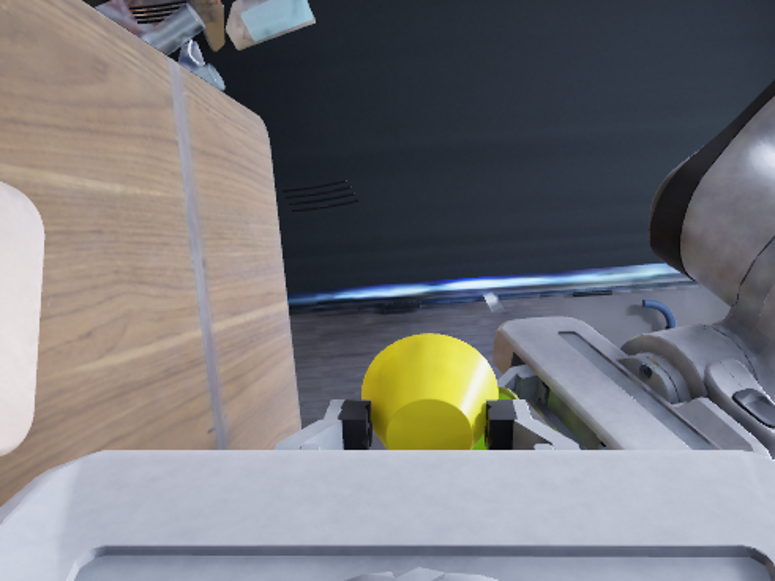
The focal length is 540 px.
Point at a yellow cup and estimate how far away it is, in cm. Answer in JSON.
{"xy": [426, 371], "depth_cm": 18.8}
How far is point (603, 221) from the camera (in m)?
1.710
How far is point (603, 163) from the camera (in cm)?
169.7
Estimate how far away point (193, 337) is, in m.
0.429
